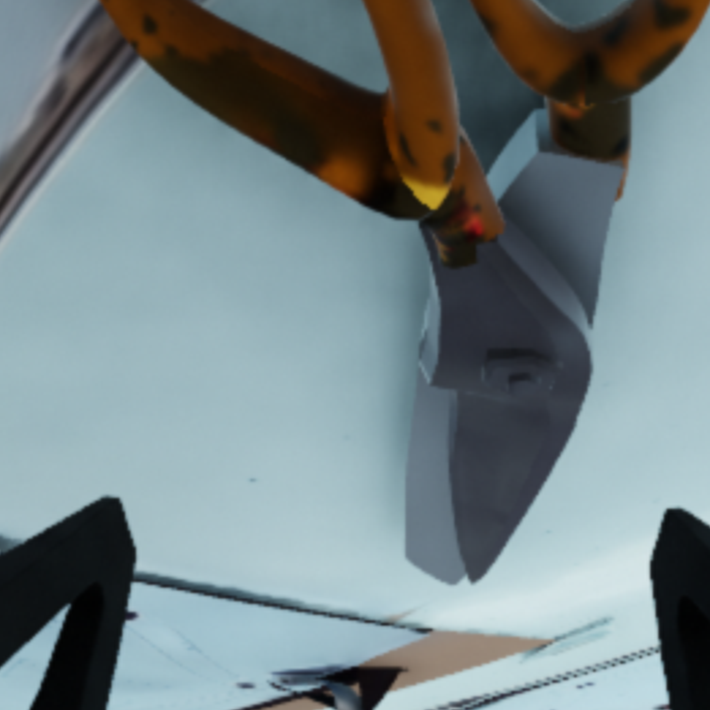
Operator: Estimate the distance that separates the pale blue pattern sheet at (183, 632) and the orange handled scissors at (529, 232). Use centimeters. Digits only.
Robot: 28.4
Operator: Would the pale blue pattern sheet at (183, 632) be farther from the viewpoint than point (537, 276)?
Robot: Yes
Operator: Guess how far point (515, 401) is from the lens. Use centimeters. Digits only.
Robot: 13.5
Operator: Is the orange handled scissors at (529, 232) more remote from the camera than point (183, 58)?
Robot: Yes
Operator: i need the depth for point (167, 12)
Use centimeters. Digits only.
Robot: 7.8
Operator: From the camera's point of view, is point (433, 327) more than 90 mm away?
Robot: Yes
